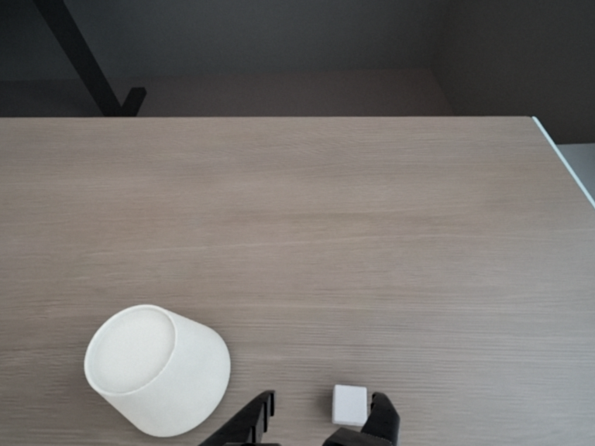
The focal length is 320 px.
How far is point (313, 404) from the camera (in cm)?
21.2
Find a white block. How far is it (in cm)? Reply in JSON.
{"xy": [351, 413], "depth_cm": 19.2}
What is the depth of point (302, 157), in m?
0.357
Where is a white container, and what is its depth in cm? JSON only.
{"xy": [173, 386], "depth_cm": 16.9}
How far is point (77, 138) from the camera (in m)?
0.378
